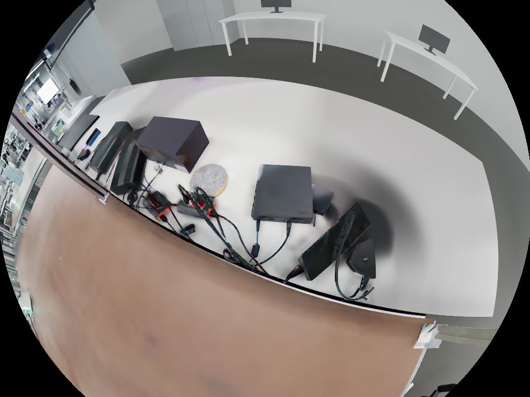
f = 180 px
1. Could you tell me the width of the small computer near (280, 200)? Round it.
0.14 metres
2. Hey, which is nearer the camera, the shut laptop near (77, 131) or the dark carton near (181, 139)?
The dark carton
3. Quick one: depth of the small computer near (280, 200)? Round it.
0.43 metres
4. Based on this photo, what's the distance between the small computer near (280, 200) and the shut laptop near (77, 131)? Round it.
1.65 metres
